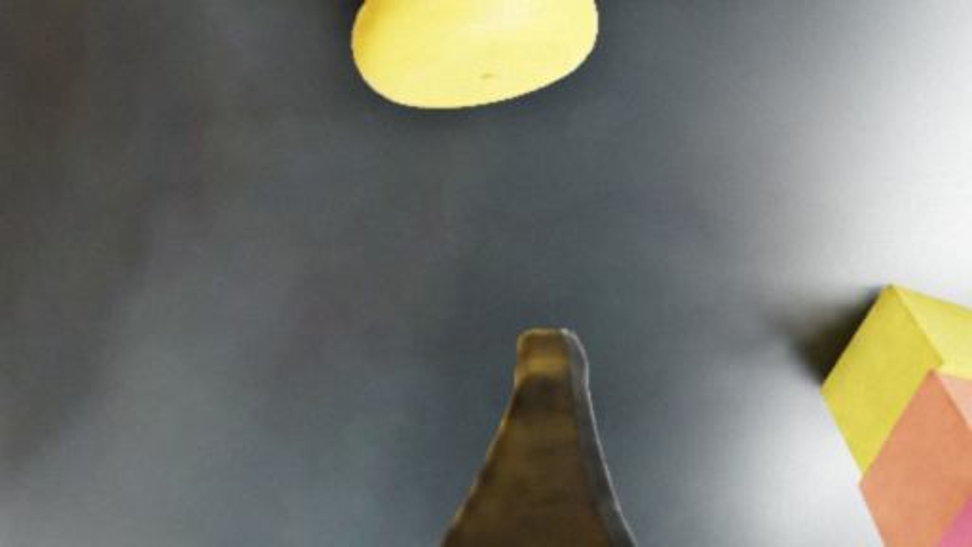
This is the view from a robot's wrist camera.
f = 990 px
The yellow cube block @ 938,337, left of the hand or right of it?
right
What forward advance puts the fingertips level with the yellow cube block @ 938,337? No need to be exact.
3 inches
tool tip to the surface at 253,306, distance please
No need to be exact.
6 inches
How long is a straight line from the fingertips to the surface at 741,321? No need to be exact.
5 inches
